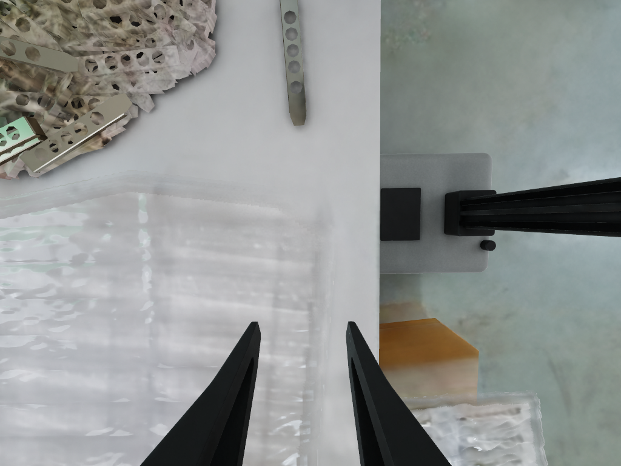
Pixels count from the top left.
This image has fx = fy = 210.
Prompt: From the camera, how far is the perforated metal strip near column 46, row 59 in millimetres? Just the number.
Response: 192

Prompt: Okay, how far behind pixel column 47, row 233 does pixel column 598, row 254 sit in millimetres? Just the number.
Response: 777

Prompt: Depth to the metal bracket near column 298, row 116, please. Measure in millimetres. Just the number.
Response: 207

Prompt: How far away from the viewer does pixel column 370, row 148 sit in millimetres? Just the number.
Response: 217

